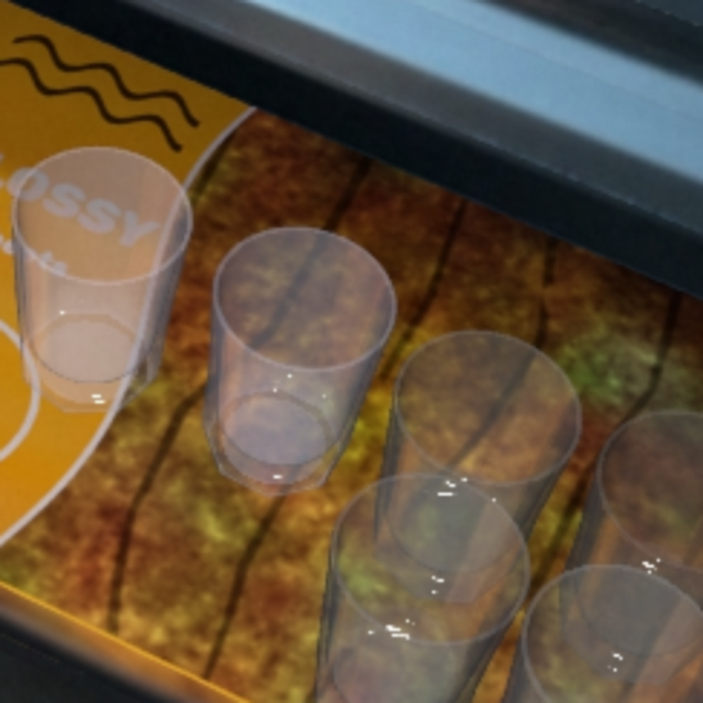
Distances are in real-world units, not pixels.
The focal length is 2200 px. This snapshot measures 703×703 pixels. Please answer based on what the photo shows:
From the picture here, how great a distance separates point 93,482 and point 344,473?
75 mm

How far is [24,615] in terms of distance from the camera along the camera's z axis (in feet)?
2.039

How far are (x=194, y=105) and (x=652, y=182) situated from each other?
377 mm

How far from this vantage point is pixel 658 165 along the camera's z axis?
0.381 m

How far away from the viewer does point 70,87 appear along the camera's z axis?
2.407 ft

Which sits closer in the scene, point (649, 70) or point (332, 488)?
point (649, 70)

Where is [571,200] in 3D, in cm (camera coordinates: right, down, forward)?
(3.8, -2.6, 38.3)

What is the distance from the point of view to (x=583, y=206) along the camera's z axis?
1.255 feet

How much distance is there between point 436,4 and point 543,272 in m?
0.318

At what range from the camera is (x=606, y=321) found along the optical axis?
707mm

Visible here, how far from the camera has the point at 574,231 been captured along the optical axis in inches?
15.28

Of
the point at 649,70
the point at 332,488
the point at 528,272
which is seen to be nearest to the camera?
the point at 649,70

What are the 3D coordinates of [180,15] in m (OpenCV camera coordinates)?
(-0.031, -0.060, 0.390)

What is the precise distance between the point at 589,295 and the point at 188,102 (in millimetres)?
149

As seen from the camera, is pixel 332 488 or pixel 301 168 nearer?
pixel 332 488

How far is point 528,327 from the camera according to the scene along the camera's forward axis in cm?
70.0

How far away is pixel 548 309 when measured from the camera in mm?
706
